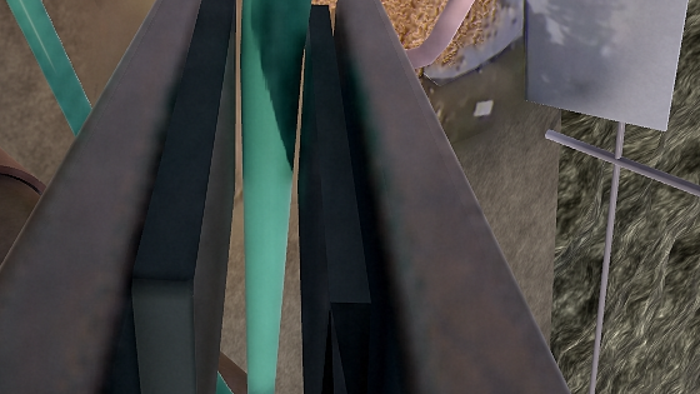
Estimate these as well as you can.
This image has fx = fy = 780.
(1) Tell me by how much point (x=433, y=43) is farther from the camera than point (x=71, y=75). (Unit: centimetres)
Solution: 5.7 cm.
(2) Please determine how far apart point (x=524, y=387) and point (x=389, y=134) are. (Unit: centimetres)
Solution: 2.1 cm.
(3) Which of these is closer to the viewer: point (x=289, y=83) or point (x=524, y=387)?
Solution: Point (x=524, y=387).
